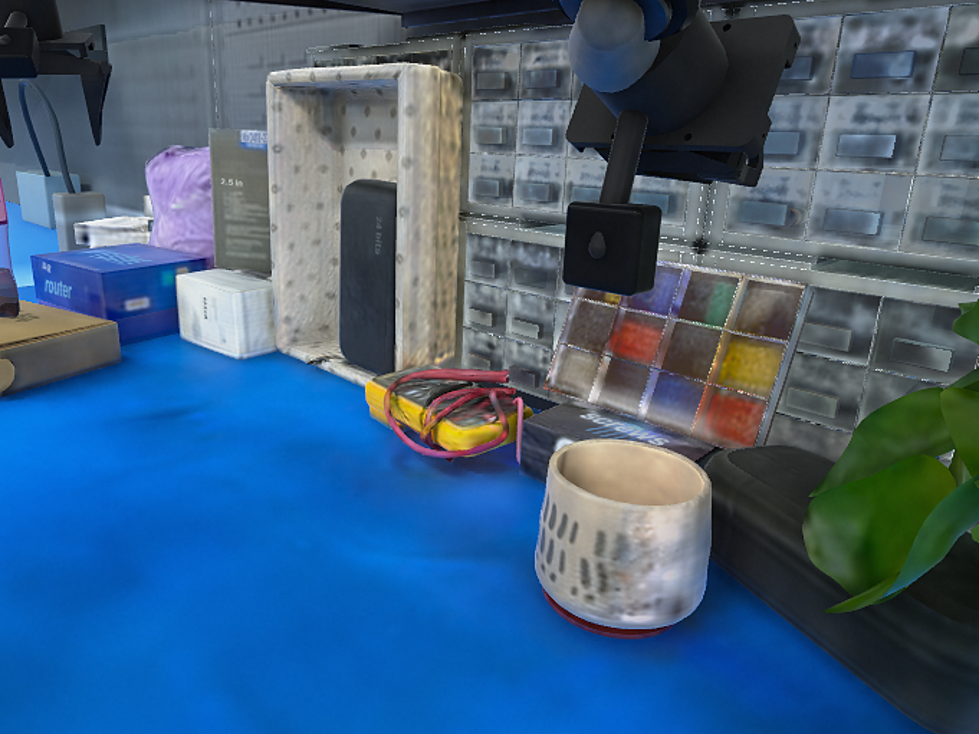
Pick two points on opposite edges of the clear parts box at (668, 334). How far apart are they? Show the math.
Physical size ≈ 19.3 cm
Edge pixels: (569, 303), (788, 373)
Apparent size = √((788 − 569)² + (373 − 303)²) = 230 px
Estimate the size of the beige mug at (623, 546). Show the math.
Physical size ≈ 12.1 cm
Edge pixels: (612, 627), (638, 442)
Apparent size = √((638 − 612)² + (627 − 442)²) = 187 px
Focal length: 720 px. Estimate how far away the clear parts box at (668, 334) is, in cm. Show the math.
Depth = focal length × physical size / apparent size = 720 × 19.3 / 230 = 60.4 cm
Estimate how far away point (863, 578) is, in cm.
34.7
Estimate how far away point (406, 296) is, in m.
0.742
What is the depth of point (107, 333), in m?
0.867
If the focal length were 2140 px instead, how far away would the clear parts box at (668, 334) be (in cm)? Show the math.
Depth = focal length × physical size / apparent size = 2140 × 19.3 / 230 = 179.6 cm
